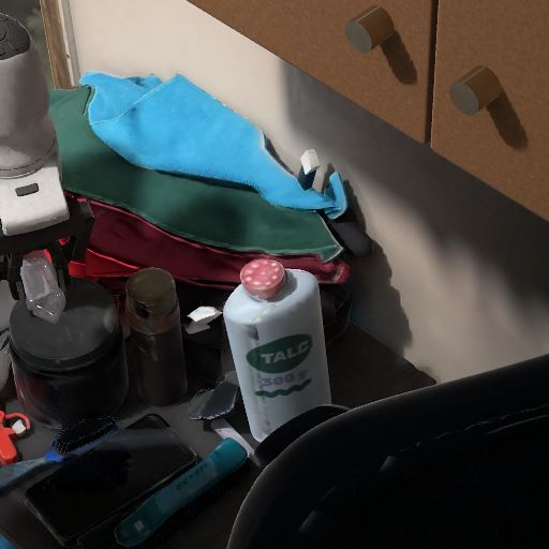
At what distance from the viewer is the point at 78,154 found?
193.8 cm

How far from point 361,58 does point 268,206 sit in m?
0.675

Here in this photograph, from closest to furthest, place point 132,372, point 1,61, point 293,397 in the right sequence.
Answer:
1. point 1,61
2. point 293,397
3. point 132,372

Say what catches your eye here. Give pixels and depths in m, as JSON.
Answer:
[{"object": "white powder bottle", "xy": [273, 364], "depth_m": 1.699}, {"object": "brown gold capped bottle", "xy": [157, 343], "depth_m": 1.753}, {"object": "blue hair brush", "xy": [79, 438], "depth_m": 1.778}, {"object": "light blue towel", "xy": [138, 118], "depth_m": 1.925}, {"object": "teal long brush", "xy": [180, 509], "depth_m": 1.708}]

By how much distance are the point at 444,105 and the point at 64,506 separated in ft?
2.589

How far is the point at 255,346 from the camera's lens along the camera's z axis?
1.679 meters

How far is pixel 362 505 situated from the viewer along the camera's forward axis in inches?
60.22

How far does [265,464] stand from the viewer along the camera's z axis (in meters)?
1.595

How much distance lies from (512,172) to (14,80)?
1.860 feet

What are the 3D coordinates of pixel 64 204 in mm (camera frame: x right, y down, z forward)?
(-196, -66, 1564)

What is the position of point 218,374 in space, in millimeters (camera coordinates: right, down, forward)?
(-61, 109, 1823)

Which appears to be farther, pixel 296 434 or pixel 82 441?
pixel 82 441

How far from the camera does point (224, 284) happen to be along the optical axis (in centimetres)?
183.4

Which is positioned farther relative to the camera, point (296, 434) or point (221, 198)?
point (221, 198)

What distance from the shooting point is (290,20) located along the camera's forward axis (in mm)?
1182

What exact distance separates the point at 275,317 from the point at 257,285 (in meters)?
0.039

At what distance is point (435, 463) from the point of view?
1.513m

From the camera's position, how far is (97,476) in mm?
1758
